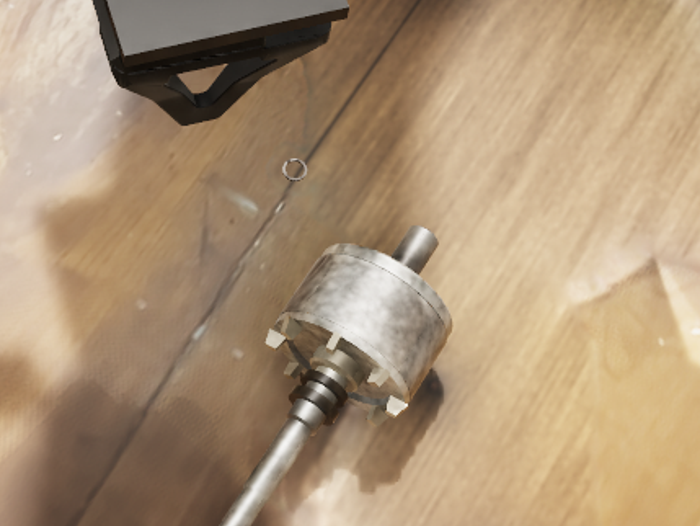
Q1. Tell me how far into the scene the silver motor rotor at pixel (351, 330) sits, measured from the camera.
A1. Approximately 0.535 meters.

Q2. Report the depth value at the point at (682, 48).
A2. Approximately 0.659 meters.

Q3. Is the point at (299, 0) nearer than 0.28 meters to the camera or not?
A3. No.

